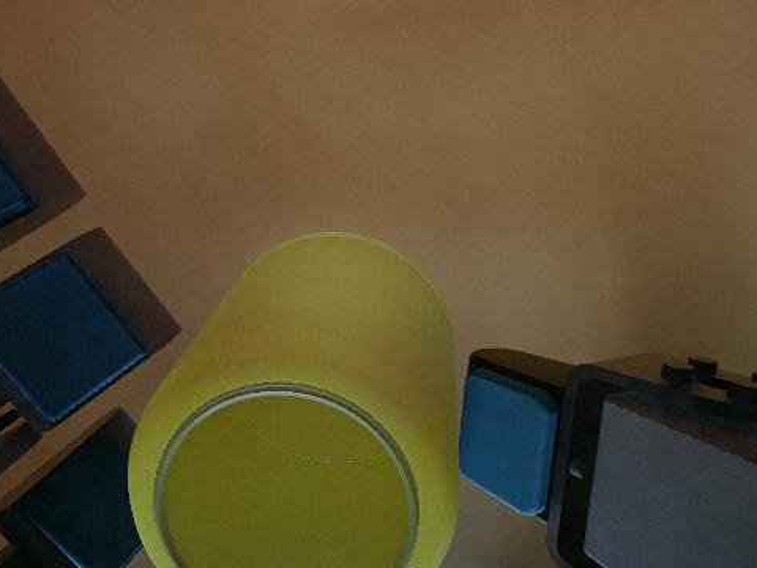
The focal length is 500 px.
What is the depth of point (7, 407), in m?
0.260
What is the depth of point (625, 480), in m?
0.073
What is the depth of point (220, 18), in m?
0.212
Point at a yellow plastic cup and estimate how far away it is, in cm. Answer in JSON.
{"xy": [311, 415], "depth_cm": 7.7}
